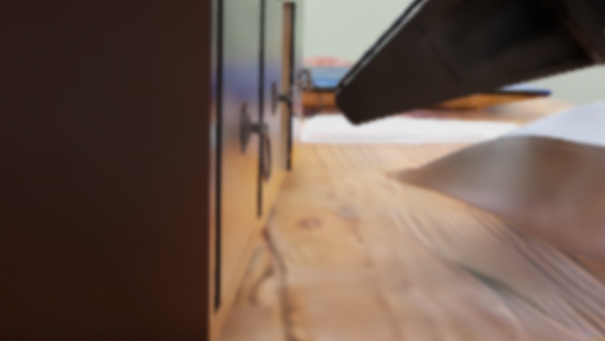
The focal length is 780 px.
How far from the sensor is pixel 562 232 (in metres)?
0.297

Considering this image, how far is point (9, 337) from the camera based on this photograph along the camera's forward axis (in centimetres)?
20.6

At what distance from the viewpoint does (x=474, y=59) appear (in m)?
0.213

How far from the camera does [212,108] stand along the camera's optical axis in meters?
0.195

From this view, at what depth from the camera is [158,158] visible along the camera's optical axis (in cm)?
19.6

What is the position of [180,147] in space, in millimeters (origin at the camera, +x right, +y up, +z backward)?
(-29, 6, -195)

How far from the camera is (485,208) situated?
35.5 centimetres

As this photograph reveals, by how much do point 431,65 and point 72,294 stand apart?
0.359ft

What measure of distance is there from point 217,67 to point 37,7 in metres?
0.043

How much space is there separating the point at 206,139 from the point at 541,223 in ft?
0.562

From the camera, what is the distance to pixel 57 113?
7.69 inches

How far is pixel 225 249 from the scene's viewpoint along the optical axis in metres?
0.219

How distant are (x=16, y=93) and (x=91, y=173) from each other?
2.5 cm

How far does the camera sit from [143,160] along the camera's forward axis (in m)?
0.196

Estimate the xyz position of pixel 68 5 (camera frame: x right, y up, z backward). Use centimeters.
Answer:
(-5.4, 3.9, -19.0)

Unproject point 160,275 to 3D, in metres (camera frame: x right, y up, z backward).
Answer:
(-0.034, -0.025, -0.201)

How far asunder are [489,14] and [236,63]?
74 millimetres
